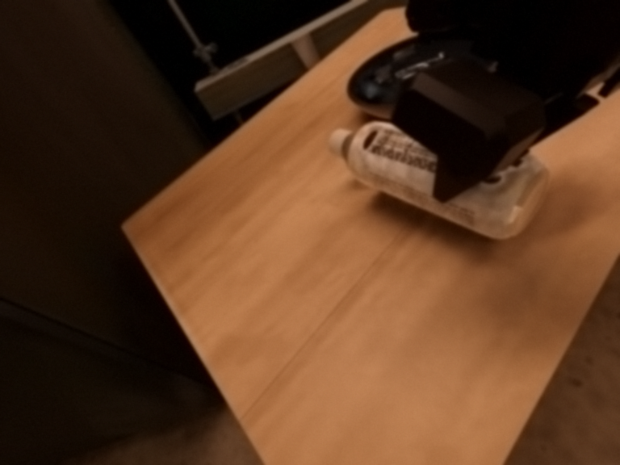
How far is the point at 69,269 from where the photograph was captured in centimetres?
48.0

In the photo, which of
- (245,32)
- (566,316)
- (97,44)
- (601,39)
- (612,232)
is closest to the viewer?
(601,39)

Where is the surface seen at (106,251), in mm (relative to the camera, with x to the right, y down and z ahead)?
(-393, 37, 566)

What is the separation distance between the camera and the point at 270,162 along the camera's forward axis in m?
0.485

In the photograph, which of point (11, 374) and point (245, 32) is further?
point (245, 32)

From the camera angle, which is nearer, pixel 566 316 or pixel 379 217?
pixel 566 316

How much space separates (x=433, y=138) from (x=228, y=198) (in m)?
0.371

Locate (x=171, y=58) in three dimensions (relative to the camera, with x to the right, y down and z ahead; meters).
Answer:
(-0.552, -0.694, 1.170)

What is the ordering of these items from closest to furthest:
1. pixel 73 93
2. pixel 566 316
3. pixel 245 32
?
pixel 566 316 < pixel 73 93 < pixel 245 32

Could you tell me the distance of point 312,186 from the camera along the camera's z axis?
0.403 meters

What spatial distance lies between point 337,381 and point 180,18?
1.179 m

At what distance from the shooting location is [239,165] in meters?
0.519

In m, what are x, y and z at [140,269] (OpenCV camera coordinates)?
(-0.365, 0.079, 0.634)

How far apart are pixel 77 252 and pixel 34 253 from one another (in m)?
0.070

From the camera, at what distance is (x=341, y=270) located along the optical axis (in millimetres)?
299

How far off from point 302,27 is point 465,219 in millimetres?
1129

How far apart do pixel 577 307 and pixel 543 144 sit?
0.598 ft

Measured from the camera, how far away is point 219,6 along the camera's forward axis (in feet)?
3.299

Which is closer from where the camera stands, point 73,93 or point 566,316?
point 566,316

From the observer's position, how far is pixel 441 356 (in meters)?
0.217

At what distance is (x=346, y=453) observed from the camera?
0.202m

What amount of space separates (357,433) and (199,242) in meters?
0.311

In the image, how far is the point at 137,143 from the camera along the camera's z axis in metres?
0.821
